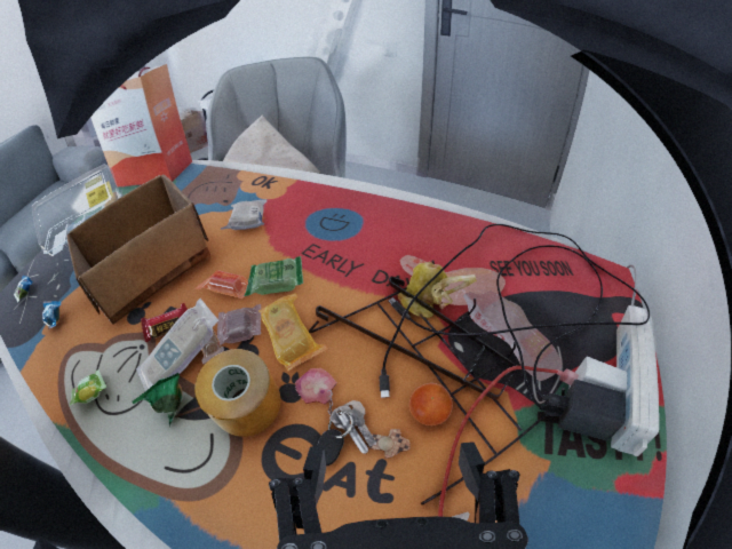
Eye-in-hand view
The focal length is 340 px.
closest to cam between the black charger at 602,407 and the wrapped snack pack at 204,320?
black charger
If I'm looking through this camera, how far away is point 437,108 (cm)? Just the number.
174.1
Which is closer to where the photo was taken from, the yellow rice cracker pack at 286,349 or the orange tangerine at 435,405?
orange tangerine
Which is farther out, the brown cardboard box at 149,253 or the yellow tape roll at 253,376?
brown cardboard box
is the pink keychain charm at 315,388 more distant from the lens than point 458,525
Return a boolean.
True
